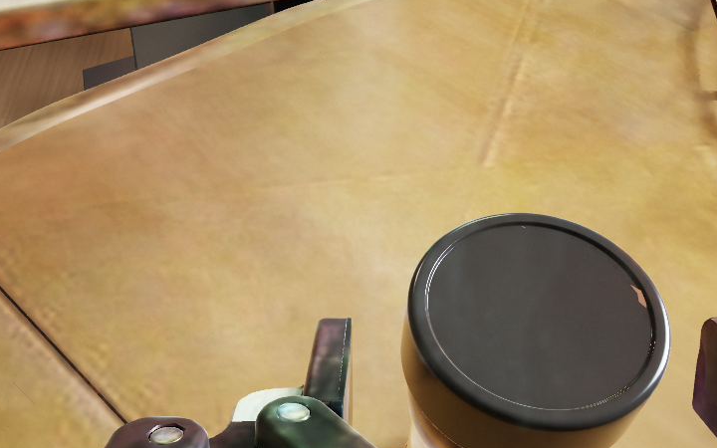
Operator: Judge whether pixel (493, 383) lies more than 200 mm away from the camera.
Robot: No.
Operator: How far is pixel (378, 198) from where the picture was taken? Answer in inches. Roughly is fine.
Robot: It's about 12 in away.
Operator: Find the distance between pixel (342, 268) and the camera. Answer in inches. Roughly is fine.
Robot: That's 11 in.
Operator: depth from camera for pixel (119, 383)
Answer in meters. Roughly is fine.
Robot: Maybe 0.26 m.
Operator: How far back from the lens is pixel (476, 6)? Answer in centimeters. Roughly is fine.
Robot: The depth is 38 cm.
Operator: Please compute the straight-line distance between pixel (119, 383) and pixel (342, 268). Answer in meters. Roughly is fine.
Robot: Best guess: 0.09 m.
